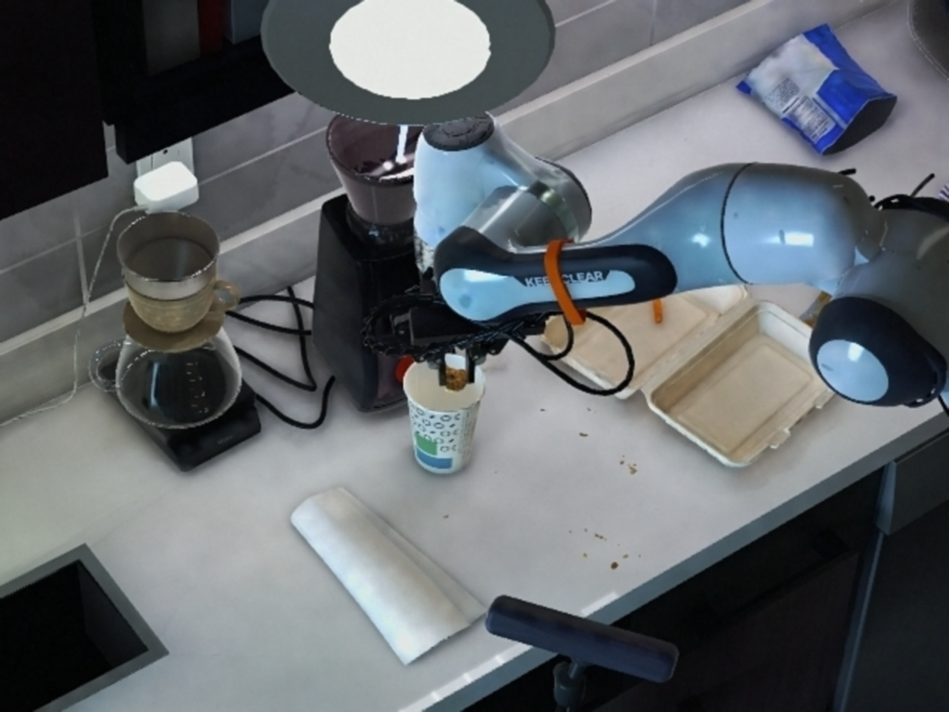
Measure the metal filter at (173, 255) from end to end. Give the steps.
Actual size ≈ 10.7 cm
Endpoints: (117, 255), (217, 255)
Apparent size = 217 - 117 = 100 px
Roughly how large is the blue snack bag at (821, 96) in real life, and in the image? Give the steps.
Actual size ≈ 16.8 cm
Endpoints: (775, 49), (863, 139)
Apparent size = √((863 - 775)² + (139 - 49)²) = 126 px
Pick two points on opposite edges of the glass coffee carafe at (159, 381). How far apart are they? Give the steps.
Actual size ≈ 15.7 cm
Endpoints: (99, 387), (241, 373)
Apparent size = √((241 - 99)² + (387 - 373)²) = 143 px
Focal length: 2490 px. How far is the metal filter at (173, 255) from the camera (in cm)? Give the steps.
Distance from the camera = focal length × actual size / apparent size = 2490 × 10.7 / 100 = 266.4 cm
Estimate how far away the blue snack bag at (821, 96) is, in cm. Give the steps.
Distance from the camera = focal length × actual size / apparent size = 2490 × 16.8 / 126 = 332.0 cm
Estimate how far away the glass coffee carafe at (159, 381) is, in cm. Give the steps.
Distance from the camera = focal length × actual size / apparent size = 2490 × 15.7 / 143 = 273.4 cm
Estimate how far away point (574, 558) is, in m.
2.666
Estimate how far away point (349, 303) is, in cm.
272.2
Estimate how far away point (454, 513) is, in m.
2.705
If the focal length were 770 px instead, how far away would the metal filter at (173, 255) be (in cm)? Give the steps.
Distance from the camera = focal length × actual size / apparent size = 770 × 10.7 / 100 = 82.4 cm
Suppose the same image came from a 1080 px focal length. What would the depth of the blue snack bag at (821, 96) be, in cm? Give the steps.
Distance from the camera = focal length × actual size / apparent size = 1080 × 16.8 / 126 = 144.0 cm
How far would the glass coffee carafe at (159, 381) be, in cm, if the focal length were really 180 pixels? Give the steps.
Distance from the camera = focal length × actual size / apparent size = 180 × 15.7 / 143 = 19.8 cm
